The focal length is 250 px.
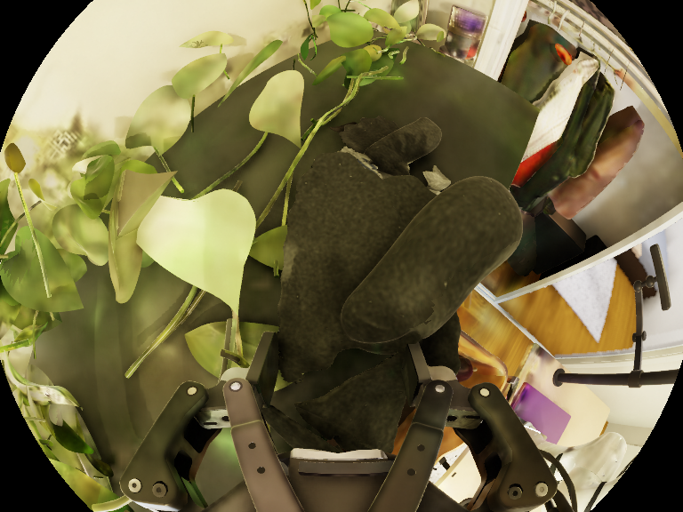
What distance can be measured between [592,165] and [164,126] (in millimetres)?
1299

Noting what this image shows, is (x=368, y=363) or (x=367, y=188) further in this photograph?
(x=368, y=363)

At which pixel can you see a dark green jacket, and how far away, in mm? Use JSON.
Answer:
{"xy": [589, 133], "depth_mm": 484}

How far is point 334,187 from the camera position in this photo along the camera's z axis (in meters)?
0.15

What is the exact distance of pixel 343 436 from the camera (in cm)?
10.7

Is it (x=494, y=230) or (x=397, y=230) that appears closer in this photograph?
(x=494, y=230)

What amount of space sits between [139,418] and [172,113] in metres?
0.31

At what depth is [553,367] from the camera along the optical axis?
0.57 m

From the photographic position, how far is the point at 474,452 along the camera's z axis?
6.8cm

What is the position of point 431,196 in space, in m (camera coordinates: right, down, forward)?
(0.055, -0.036, 0.141)

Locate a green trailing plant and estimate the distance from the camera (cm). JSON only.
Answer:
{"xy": [203, 254], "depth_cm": 13.9}

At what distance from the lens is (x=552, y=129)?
1.809ft

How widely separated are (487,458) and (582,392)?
3.546 ft

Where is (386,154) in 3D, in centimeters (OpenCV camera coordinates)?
(3.9, -8.9, 19.9)

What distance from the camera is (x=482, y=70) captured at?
1.695 ft

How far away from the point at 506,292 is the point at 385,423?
1970 millimetres

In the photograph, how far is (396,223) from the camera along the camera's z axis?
13.7cm

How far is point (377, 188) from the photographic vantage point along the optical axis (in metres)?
0.14

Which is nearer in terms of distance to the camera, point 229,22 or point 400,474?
point 400,474
